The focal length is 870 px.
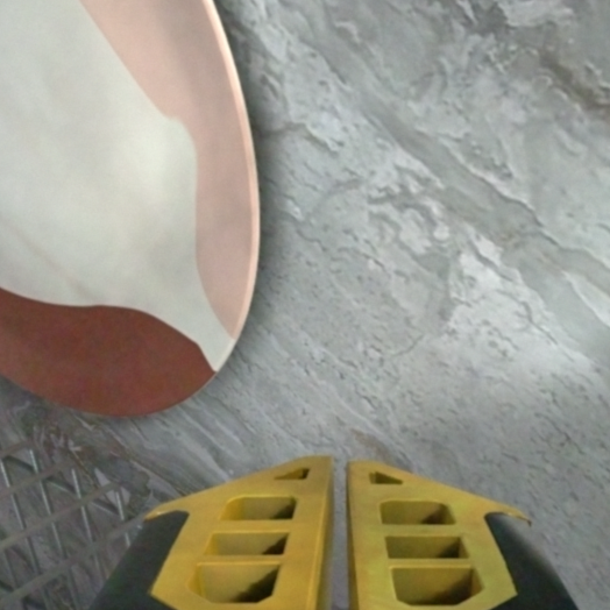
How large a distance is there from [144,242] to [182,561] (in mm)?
195

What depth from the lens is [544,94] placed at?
193 millimetres

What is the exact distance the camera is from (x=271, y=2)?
22.5 cm

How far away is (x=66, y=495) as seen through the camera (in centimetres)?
43.0

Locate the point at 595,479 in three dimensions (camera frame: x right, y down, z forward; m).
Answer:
(0.081, 0.048, 0.235)

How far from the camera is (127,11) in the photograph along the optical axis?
0.25 m

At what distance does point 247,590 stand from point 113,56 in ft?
0.63

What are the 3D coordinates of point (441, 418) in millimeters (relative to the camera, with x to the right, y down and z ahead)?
(41, 34, 258)

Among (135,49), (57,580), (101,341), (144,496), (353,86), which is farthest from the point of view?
(57,580)

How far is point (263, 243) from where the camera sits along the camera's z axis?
0.877ft

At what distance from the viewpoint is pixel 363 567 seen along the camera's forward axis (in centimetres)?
10.8

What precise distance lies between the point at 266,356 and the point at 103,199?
0.247 ft

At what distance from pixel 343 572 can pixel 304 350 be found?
0.327 ft

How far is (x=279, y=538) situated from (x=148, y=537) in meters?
0.02

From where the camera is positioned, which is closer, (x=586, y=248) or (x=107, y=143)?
(x=586, y=248)

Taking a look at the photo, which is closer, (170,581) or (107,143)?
(170,581)

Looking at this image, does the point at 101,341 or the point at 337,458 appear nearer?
the point at 337,458

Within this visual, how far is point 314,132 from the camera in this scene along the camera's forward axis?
0.773 ft

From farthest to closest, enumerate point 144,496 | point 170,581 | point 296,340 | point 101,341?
point 144,496 → point 101,341 → point 296,340 → point 170,581

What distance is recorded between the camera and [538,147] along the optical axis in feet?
0.66

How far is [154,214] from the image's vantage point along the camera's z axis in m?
0.28

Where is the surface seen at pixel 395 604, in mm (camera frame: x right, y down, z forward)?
(10, 35, 98)

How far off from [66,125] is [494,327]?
15.3 centimetres
